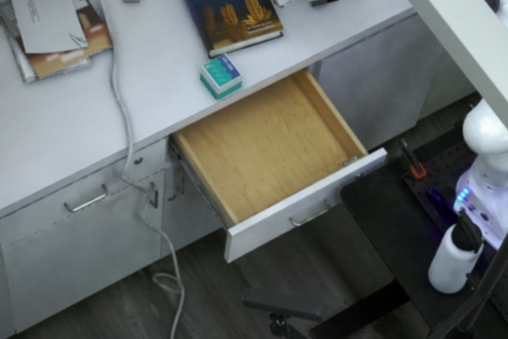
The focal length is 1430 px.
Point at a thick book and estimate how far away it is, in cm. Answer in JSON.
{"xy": [227, 4], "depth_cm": 351.9}
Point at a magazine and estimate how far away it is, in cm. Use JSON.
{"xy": [94, 38], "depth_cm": 346.0}
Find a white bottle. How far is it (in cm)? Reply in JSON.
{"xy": [449, 279], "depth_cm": 325.7}
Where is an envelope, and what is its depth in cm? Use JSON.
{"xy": [40, 16], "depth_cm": 346.7}
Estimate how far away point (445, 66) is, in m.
4.11
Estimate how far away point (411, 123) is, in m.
4.31
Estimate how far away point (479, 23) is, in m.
1.90
